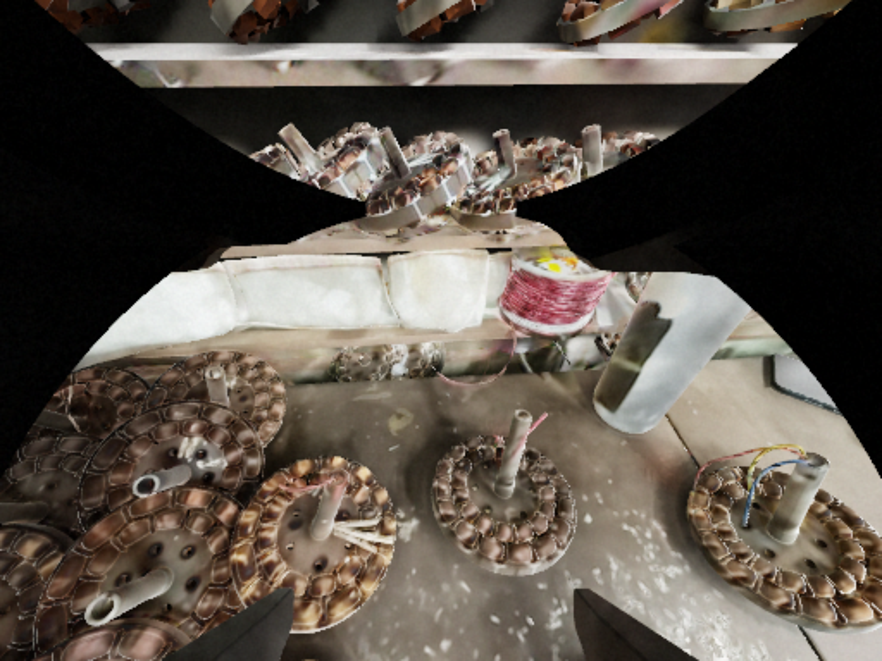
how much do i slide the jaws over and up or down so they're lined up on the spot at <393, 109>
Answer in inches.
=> 1.9in left, 13.4in up.
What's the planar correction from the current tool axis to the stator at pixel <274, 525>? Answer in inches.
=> 5.5in left, 2.8in down.
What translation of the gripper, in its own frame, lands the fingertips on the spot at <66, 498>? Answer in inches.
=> 14.0in left, 2.4in down, 9.1in forward.
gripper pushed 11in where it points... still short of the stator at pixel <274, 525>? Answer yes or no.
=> No.
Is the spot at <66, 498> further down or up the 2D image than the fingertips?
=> Up.
